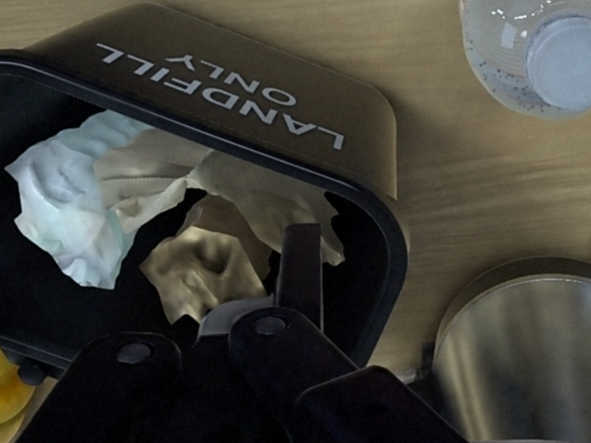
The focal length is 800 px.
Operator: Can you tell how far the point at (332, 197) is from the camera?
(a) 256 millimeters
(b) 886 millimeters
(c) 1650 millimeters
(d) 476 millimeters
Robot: d
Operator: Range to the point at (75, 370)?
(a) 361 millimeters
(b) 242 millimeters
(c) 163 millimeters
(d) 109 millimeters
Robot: d
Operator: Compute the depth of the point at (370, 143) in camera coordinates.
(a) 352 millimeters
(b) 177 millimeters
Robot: a
